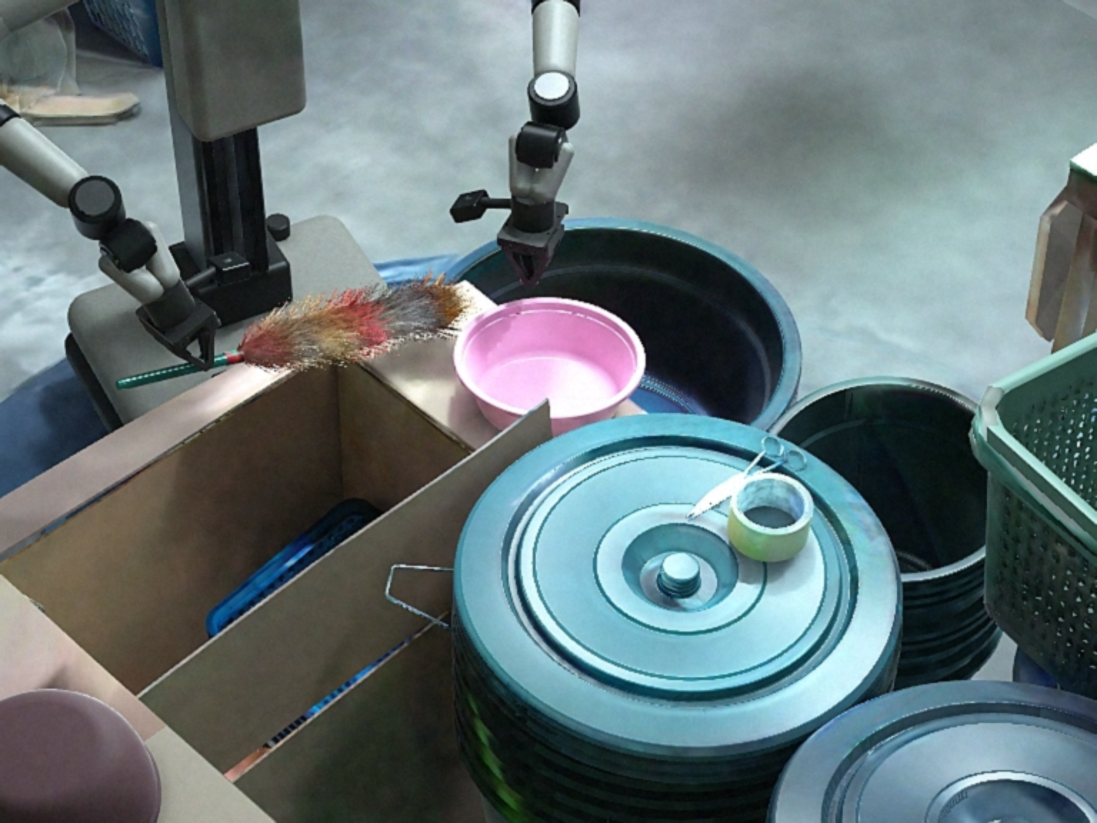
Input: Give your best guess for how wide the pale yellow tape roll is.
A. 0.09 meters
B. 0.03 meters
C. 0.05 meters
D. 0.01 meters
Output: A
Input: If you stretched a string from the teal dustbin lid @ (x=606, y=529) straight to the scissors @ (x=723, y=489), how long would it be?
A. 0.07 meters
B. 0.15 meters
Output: B
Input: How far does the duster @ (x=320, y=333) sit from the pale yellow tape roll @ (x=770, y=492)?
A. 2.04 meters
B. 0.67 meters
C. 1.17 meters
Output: B
